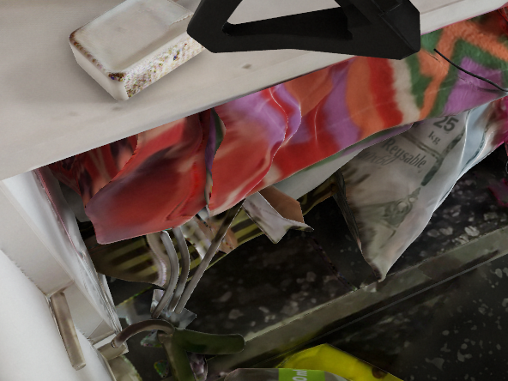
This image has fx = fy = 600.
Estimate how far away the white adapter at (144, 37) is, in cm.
31.3
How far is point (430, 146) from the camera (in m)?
0.597
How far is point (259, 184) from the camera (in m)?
0.496
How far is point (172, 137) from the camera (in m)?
0.431
